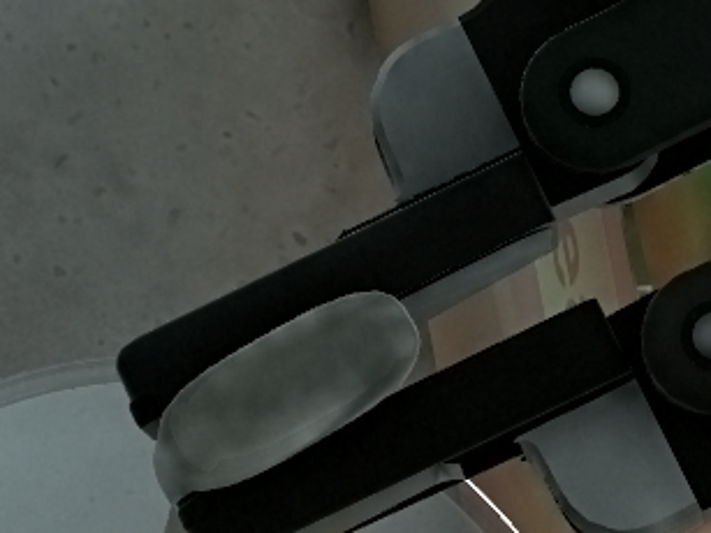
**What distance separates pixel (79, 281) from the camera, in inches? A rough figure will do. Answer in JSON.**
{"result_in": 32}

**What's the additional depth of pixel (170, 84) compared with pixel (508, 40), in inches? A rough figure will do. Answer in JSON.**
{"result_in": 16}

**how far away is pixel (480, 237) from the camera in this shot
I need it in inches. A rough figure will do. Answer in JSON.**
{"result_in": 16}

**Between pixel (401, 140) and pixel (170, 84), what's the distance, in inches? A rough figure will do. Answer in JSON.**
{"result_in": 16}

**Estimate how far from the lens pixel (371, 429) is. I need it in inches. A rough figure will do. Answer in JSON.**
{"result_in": 16}

